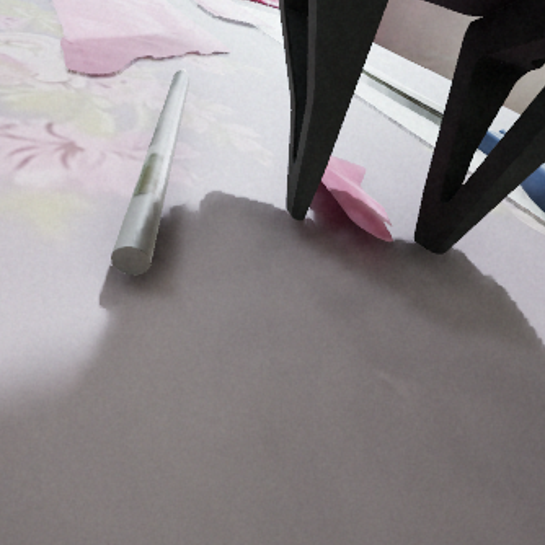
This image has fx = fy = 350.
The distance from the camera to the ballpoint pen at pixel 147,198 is 3.2 in.
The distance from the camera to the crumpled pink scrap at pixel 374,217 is 4.3 in.
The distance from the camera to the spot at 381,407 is 2.8 in.
